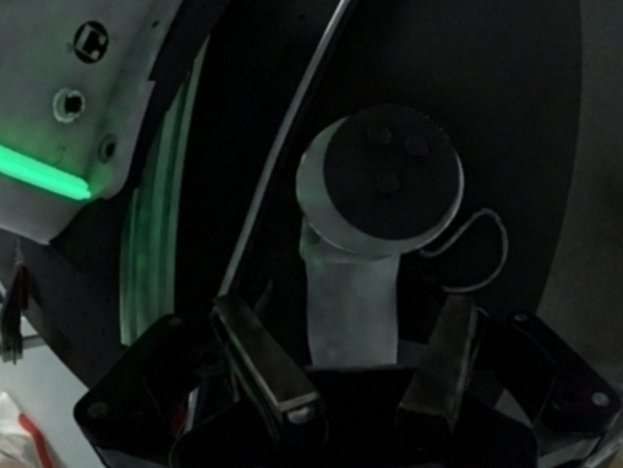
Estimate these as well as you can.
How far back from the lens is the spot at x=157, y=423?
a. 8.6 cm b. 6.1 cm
b. 6.1 cm
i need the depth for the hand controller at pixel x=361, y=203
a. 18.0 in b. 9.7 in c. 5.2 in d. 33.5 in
c. 5.2 in
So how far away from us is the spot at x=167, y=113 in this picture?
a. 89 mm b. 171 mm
b. 171 mm
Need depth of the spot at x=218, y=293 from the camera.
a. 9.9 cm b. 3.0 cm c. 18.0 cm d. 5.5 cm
c. 18.0 cm
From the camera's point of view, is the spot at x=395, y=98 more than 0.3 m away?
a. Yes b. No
b. No
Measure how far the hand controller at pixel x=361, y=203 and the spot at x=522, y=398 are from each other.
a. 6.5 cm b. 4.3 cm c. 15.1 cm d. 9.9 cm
d. 9.9 cm
